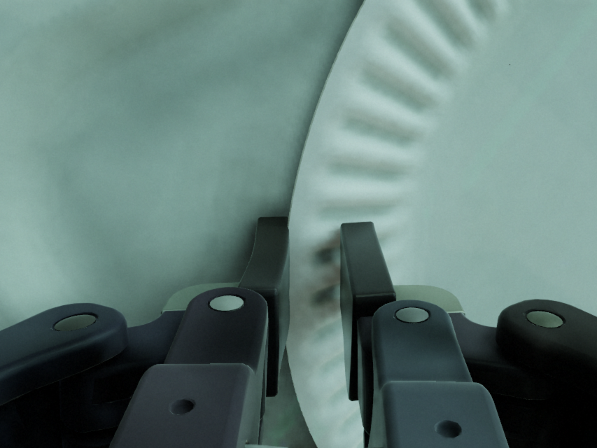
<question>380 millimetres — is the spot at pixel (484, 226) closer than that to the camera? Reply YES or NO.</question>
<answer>YES</answer>
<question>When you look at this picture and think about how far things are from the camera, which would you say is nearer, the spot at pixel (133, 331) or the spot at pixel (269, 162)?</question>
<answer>the spot at pixel (133, 331)</answer>
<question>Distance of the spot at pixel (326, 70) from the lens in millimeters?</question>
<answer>129 millimetres</answer>
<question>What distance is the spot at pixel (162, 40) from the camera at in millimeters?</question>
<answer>114 millimetres</answer>
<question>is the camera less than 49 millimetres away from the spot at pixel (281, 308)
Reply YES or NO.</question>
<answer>NO</answer>
